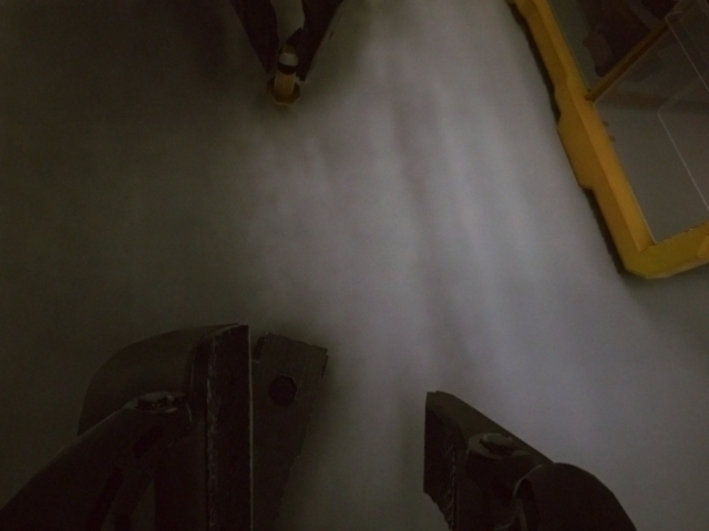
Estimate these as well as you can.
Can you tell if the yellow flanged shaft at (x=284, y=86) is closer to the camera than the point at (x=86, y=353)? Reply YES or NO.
NO

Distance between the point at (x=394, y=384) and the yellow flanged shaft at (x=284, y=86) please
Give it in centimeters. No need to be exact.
16 cm

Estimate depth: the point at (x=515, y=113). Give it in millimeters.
291 mm

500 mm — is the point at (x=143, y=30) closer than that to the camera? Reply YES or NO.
YES

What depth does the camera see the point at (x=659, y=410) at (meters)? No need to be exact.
0.22 m

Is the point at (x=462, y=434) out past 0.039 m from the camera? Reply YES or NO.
YES

